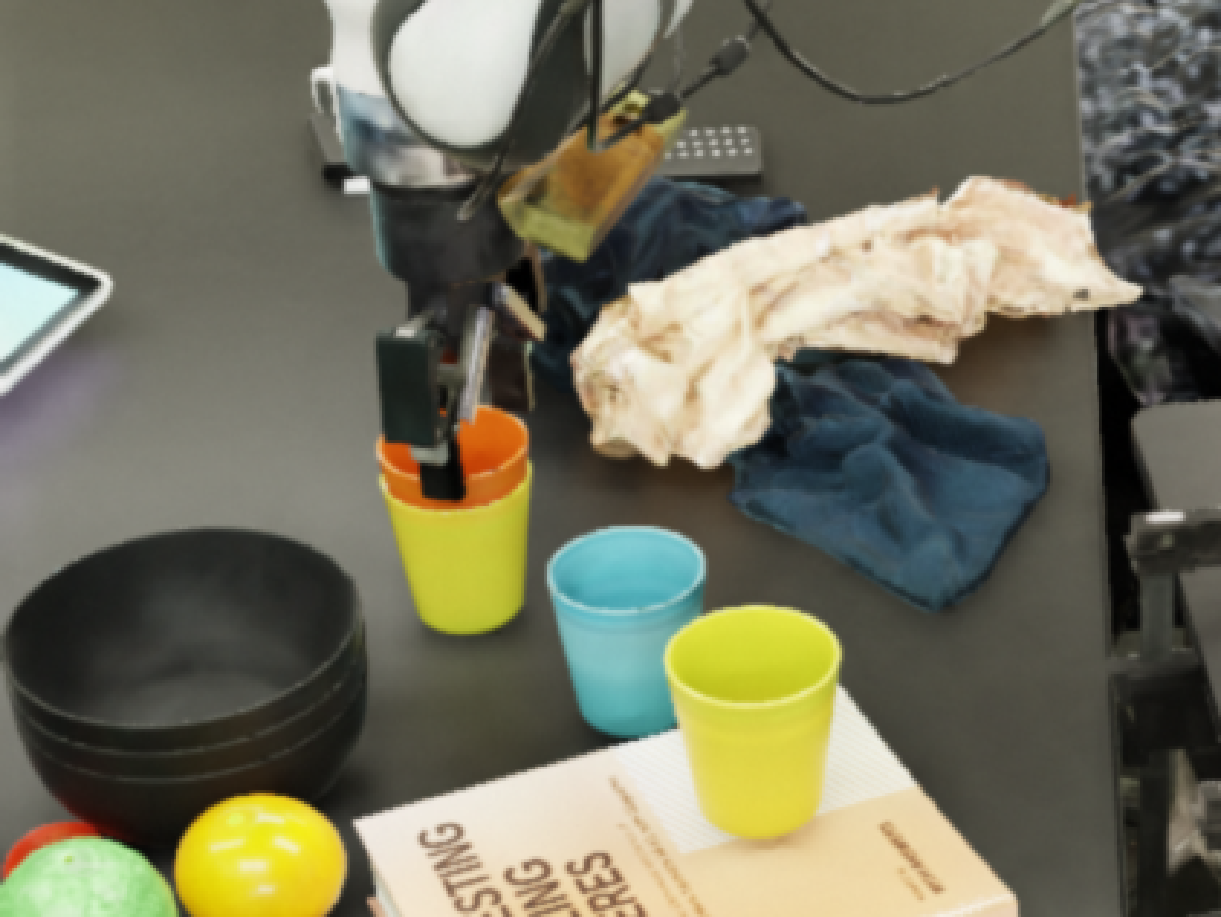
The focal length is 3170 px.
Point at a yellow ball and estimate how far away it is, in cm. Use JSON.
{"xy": [276, 846], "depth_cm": 141.6}
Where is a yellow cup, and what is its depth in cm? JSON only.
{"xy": [730, 727], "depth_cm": 137.5}
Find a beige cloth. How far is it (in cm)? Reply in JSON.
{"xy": [635, 380], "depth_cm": 173.7}
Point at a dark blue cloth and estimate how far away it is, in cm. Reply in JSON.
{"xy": [901, 432], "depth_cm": 175.1}
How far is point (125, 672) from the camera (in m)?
1.562
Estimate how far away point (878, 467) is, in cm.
172.8
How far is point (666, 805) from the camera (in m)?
1.450
